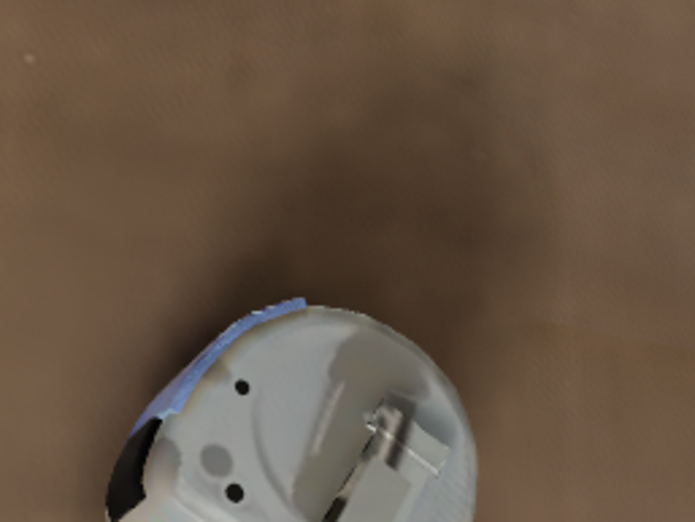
Work out how far the spot at pixel (128,225) is from the camera's viewpoint.
A) 8.4 cm B) 40.8 cm C) 3.8 cm D) 18.6 cm

B

What distance is the spot at pixel (344,458) from the camera at?
A) 12.8 cm B) 21.7 cm C) 36.8 cm D) 7.5 cm

C

What distance separates the spot at pixel (293,139) from the camera?
A) 117.0 cm B) 44.4 cm C) 72.1 cm

B

